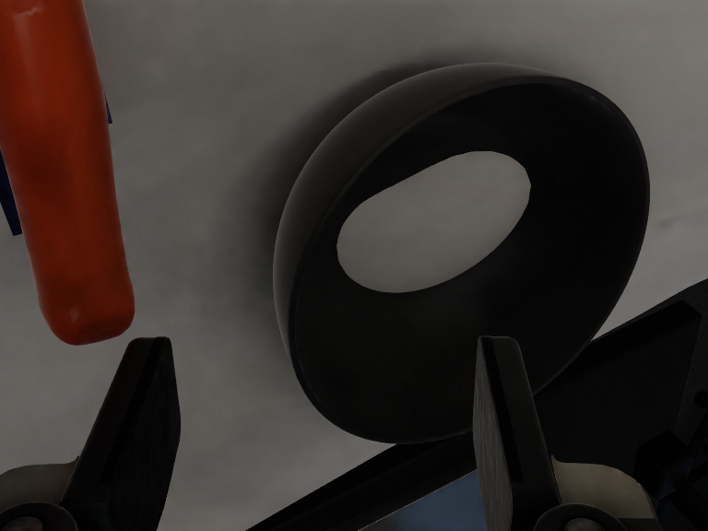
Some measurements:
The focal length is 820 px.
At what distance from the camera does the black bowl at <592, 182> appear? Use a full sentence. Along the camera's viewing axis, the black bowl at <592, 182> is 371 millimetres out.
Depth to the surface at <355, 186>, please. Use a full sentence. The picture puts the surface at <355, 186> at a depth of 355 millimetres.
Work out how far the surface at <183, 168> is from the camera's viewpoint. Use a full sentence. In camera coordinates, the surface at <183, 168> has a depth of 315 millimetres.
Okay, the surface at <535, 430> versus the surface at <430, 403>: which one's closer to the camera? Use a full sentence. Between the surface at <535, 430> and the surface at <430, 403>, the one that comes first in depth is the surface at <535, 430>.
Guess how far the surface at <451, 180> is from the lens. Use a full sentence. The camera's distance to the surface at <451, 180> comes out to 377 millimetres.
